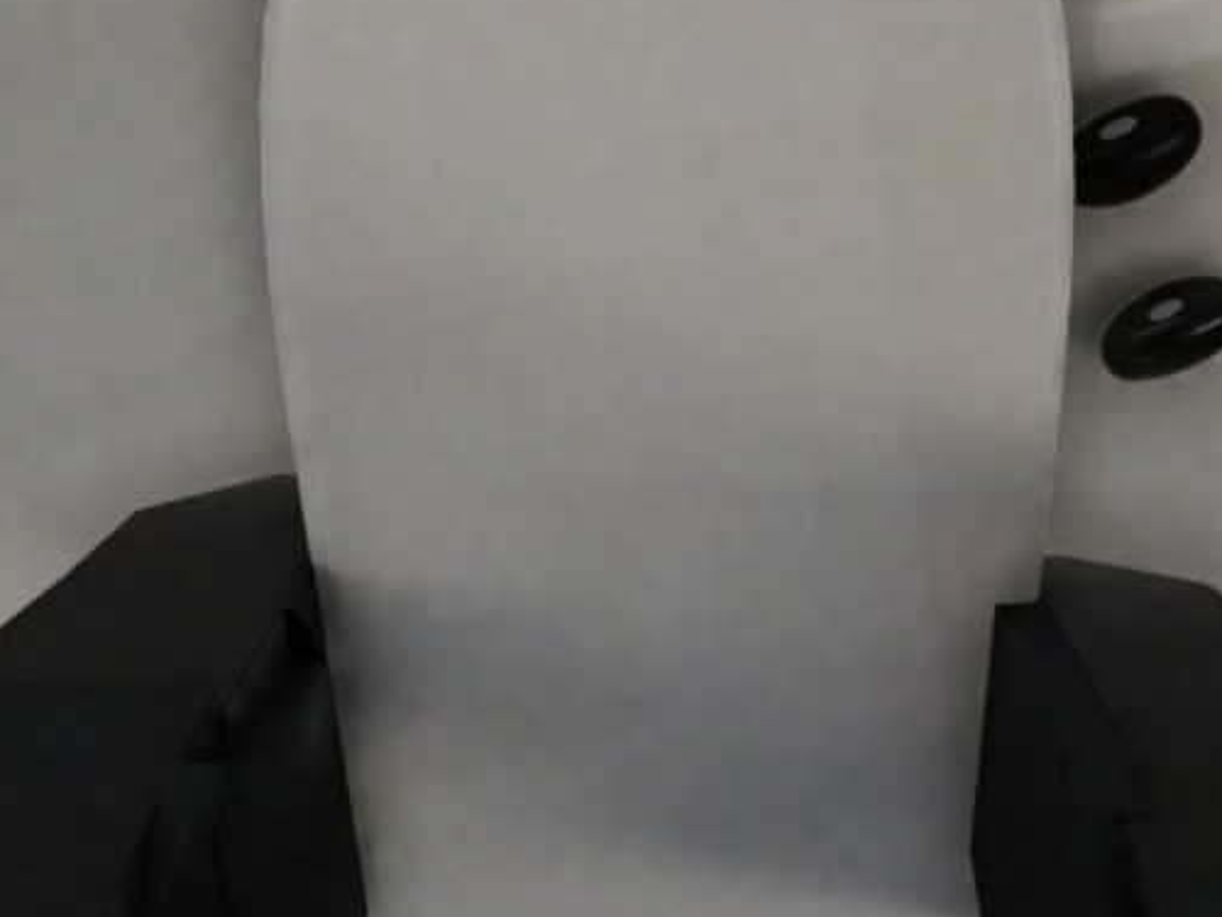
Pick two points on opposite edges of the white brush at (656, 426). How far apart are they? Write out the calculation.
Actual size ≈ 3.5 cm
Endpoints: (289, 426), (1057, 426)
Size in pixels = 1057 - 289 = 768 px
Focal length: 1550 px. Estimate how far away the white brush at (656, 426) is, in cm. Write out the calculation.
Distance = focal length · actual size / size in pixels = 1550 · 3.5 / 768 = 7.1 cm
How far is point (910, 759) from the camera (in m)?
0.080
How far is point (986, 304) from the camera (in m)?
0.068
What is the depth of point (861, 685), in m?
0.078
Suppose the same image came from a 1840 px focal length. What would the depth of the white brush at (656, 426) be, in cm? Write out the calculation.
Distance = focal length · actual size / size in pixels = 1840 · 3.5 / 768 = 8.4 cm
